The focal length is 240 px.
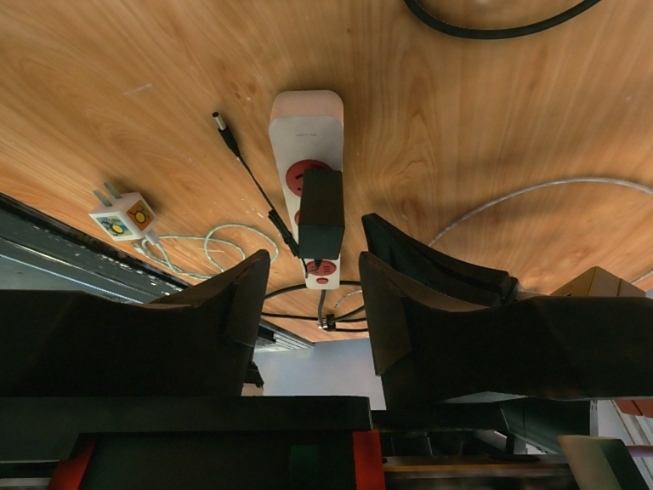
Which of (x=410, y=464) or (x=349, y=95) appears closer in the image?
(x=410, y=464)

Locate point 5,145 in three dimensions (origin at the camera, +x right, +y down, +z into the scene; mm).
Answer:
(-251, -78, 192)

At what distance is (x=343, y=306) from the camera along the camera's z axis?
0.49m

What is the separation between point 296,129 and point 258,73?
0.136 feet

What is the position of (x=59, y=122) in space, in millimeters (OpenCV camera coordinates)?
(-190, -88, 175)

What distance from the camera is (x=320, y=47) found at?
0.448ft

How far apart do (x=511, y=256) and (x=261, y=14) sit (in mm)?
365

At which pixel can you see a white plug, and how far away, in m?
(121,220), 0.213 m

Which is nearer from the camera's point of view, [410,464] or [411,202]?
[410,464]

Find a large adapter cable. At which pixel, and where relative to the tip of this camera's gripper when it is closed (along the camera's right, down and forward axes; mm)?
[568,15], offset (108, -97, -39)

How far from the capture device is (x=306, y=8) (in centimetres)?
12.3

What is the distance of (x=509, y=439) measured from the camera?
189 millimetres

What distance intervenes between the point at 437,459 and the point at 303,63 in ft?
0.58

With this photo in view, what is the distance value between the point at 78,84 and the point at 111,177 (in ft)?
0.27

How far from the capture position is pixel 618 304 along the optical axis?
3.6 centimetres

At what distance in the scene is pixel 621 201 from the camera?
0.771ft

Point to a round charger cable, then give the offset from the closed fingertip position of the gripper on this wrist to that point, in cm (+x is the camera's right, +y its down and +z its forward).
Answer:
(435, 238), offset (13.3, -0.8, 14.3)

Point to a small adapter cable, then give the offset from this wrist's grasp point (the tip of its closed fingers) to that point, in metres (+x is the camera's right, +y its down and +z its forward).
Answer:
[274,217], offset (-0.041, -0.026, 0.080)

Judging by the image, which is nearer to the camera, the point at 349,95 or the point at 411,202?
the point at 349,95

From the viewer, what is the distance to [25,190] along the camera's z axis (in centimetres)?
23.2

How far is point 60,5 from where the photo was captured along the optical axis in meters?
0.12

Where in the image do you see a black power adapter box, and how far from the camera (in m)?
[314,237], 0.140 m

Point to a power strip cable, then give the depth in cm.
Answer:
(281, 316), 53.3 cm
